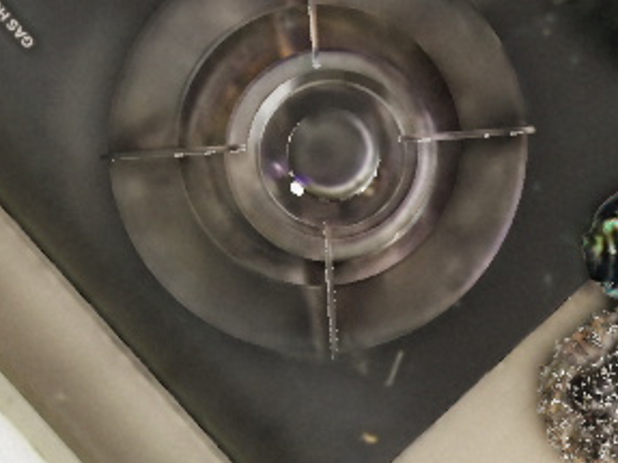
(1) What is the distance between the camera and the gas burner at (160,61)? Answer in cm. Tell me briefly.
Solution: Maybe 102.7 centimeters.
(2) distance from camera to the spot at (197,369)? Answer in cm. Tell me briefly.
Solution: Maybe 106.6 centimeters.
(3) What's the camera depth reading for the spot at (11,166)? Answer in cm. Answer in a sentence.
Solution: It's roughly 106.7 centimeters from the lens.
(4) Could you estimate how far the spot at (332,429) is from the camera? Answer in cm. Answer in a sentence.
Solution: That's 106.6 centimeters.
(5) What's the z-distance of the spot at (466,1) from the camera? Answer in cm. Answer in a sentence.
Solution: The depth is 102.6 centimeters.
